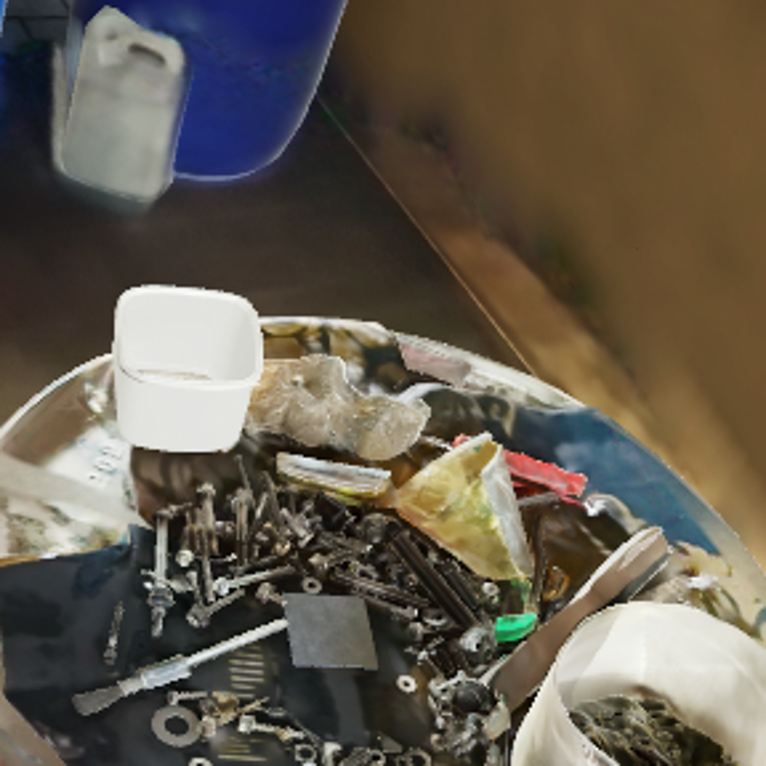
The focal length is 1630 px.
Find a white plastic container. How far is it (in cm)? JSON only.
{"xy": [158, 357], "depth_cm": 117.3}
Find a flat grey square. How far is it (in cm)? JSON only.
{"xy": [315, 621], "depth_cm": 105.4}
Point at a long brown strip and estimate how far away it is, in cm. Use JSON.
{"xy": [527, 676], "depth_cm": 104.9}
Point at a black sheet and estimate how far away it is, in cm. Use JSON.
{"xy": [43, 647], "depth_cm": 95.8}
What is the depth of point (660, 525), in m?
1.244
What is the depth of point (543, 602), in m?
1.139
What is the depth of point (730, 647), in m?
1.038
